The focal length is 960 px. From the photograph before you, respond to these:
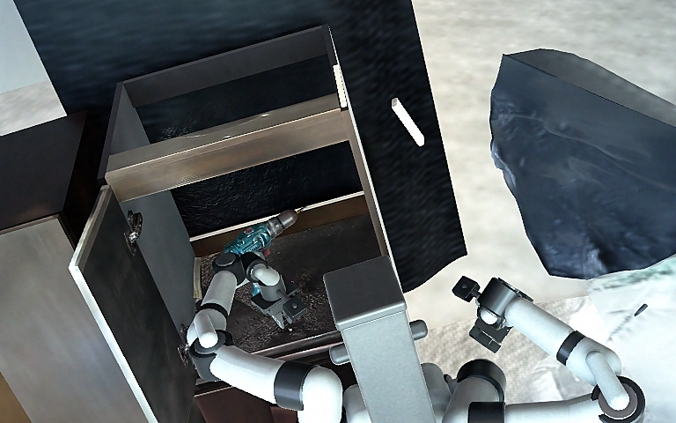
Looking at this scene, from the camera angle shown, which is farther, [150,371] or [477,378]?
[150,371]

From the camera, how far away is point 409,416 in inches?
60.97

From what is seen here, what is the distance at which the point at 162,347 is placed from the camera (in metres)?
2.096

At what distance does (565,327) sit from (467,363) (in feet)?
0.725

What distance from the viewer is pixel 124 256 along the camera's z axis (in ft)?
6.497

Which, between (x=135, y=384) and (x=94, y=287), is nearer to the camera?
(x=94, y=287)

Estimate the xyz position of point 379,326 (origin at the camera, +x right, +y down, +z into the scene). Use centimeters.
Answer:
(6.3, 17.2, 143.9)

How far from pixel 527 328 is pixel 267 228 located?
2.612 feet

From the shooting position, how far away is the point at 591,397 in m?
1.625

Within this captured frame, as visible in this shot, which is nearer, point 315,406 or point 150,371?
point 315,406

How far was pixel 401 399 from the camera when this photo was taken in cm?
152.6

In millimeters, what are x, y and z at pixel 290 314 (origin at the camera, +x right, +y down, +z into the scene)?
(-105, 229, 2150)

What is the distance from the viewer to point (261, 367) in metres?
1.770

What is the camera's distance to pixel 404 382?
150.8cm

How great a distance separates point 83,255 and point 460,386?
2.426 feet

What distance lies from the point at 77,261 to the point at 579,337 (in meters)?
0.916

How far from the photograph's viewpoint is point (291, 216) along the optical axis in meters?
2.327
